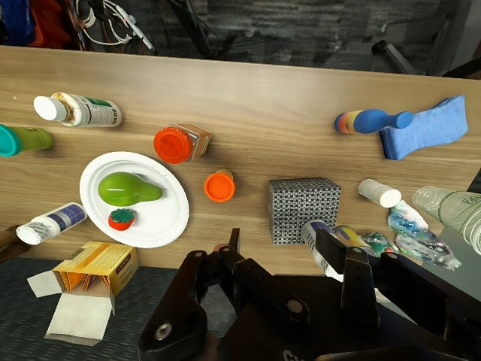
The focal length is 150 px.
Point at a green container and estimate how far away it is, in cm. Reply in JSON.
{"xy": [37, 141], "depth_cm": 26.6}
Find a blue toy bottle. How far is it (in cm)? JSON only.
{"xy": [355, 122], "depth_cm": 21.5}
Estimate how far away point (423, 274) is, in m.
0.082
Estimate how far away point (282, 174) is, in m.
0.300
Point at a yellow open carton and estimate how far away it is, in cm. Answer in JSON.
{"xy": [76, 310], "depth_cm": 30.9}
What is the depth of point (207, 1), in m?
1.019
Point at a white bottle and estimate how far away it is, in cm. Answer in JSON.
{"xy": [103, 109], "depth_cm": 23.3}
